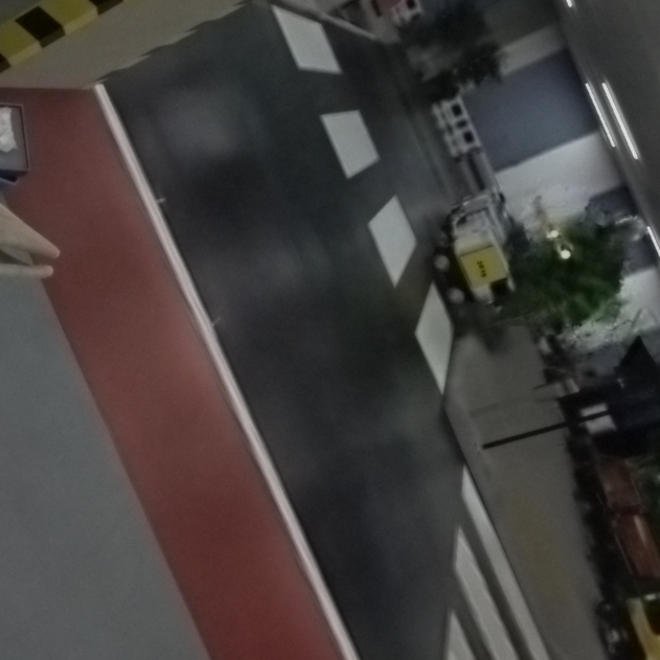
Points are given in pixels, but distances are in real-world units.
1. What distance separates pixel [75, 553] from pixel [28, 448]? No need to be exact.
About 0.3 meters.
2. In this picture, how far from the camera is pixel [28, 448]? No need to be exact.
About 1.9 meters.
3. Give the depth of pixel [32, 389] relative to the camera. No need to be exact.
About 2.0 meters.
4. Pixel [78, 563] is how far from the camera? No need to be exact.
About 2.0 meters.
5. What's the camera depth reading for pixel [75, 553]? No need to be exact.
About 2.0 meters.
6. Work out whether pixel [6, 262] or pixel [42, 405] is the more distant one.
Pixel [42, 405].
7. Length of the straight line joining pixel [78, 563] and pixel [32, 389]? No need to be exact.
About 0.4 meters.
